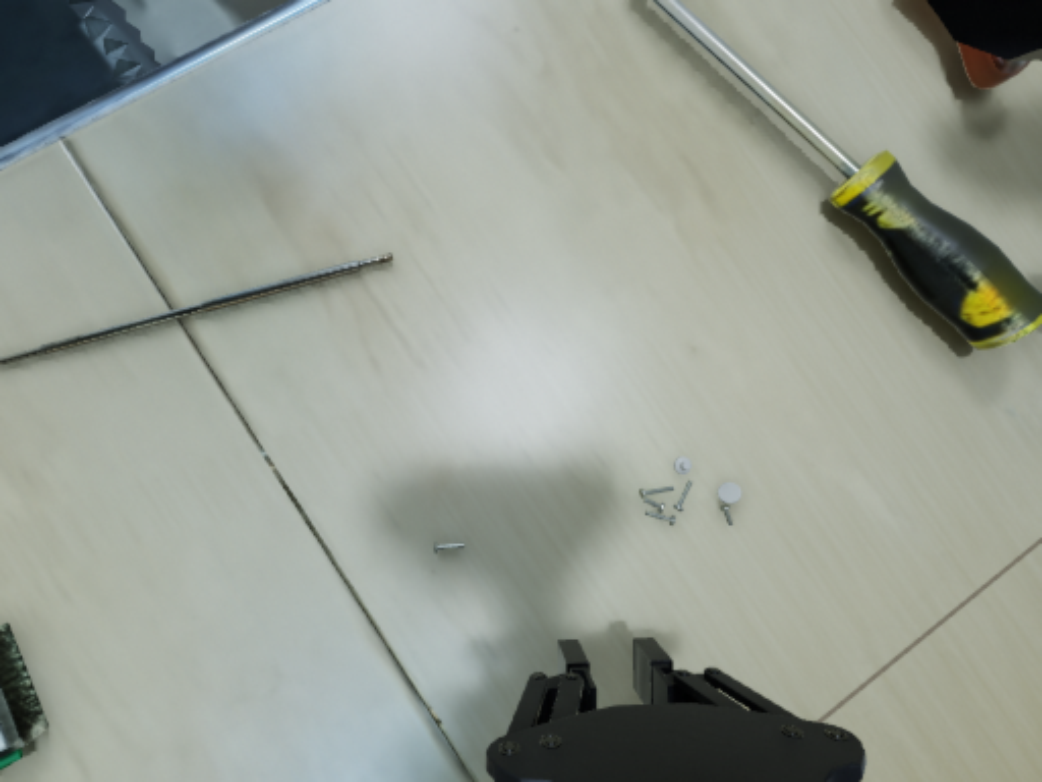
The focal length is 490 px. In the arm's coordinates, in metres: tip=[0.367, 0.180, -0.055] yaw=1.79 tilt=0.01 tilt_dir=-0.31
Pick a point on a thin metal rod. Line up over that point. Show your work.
Thin metal rod: pixel (45, 349)
Where the gripper would land: (587, 630)
Offset right in the picture ≈ -0.228 m
Offset up in the picture ≈ 0.118 m
Picture right, in the arm's axes = (cos(yaw), sin(yaw)) = (cos(1.79), sin(1.79)) = (-0.217, 0.976)
Picture up, in the arm's axes = (-sin(yaw), cos(yaw)) = (-0.976, -0.217)
Move = offset right * picture right + offset up * picture up = -0.228 * (-0.217, 0.976) + 0.118 * (-0.976, -0.217) = (-0.066, -0.248) m
Target = tip + move = (0.367, 0.180) + (-0.066, -0.248) = (0.301, -0.068) m
Length of the move = sqrt((-0.066)^2 + (-0.248)^2) = 0.257 m
Lined up before the move (within 0.02 m)? 0.257 >= 0.02, so no
